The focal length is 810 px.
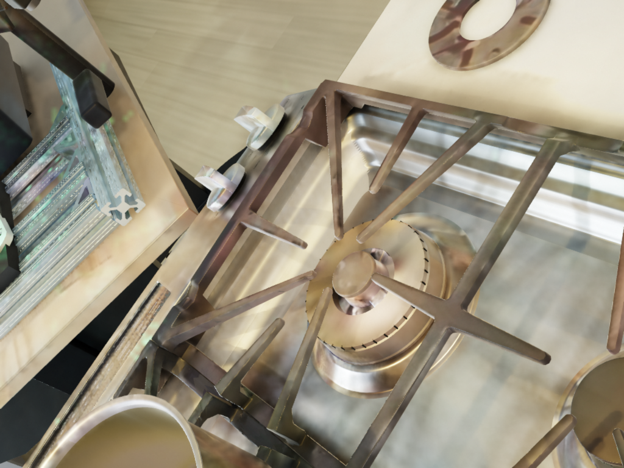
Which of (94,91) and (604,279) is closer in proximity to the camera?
(604,279)

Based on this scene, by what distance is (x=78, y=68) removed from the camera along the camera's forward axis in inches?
43.72

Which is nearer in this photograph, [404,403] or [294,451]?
[404,403]

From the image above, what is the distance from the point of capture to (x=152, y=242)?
90.3 cm

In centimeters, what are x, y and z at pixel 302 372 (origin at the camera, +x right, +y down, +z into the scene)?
(-0.7, 9.7, 57.1)

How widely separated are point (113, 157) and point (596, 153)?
62.6 centimetres

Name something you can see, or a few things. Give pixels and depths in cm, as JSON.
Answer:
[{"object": "range knob", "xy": [264, 126], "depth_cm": 76.8}]

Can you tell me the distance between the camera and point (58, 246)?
0.943 metres

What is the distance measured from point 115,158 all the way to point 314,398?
1.543 ft

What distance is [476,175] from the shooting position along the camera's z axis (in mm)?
634

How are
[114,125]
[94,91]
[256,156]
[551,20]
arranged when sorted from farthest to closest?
[114,125] → [94,91] → [256,156] → [551,20]

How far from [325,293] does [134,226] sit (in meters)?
0.414

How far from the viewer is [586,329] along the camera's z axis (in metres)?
0.532

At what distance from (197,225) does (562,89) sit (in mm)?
385

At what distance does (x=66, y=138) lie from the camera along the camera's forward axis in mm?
1080

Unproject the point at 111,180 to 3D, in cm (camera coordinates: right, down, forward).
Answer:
(-23.2, -6.2, 94.3)

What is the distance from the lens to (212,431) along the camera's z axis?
702 mm

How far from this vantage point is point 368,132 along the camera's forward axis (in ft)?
2.402
